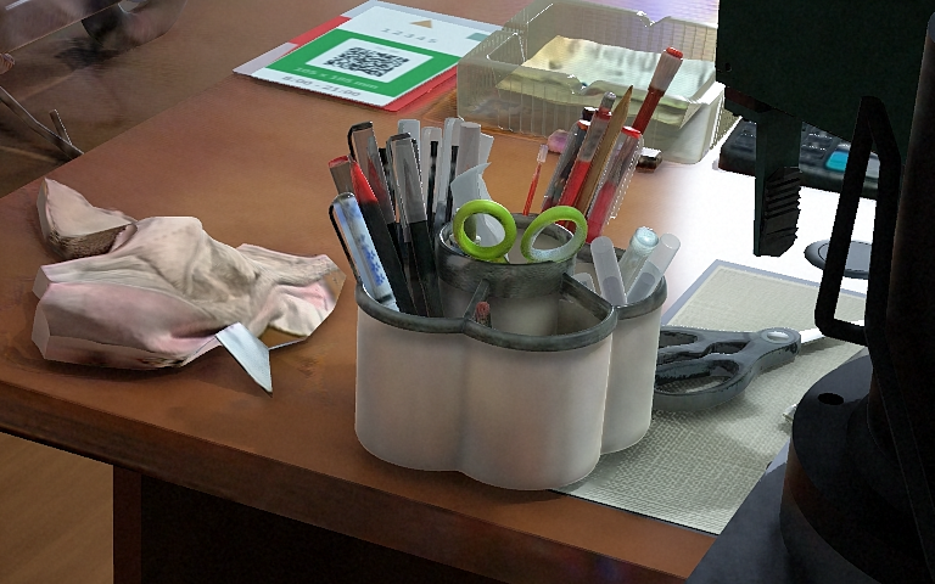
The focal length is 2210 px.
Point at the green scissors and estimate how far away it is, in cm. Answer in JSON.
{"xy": [475, 250], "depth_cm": 105.1}
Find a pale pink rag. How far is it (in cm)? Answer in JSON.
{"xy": [201, 291], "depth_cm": 115.7}
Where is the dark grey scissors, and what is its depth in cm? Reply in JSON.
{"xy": [696, 353], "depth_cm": 118.6}
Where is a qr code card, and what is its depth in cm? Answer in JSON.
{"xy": [373, 39], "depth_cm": 166.1}
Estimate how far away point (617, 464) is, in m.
1.092
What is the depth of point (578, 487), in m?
1.069
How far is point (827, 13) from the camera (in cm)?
104.1
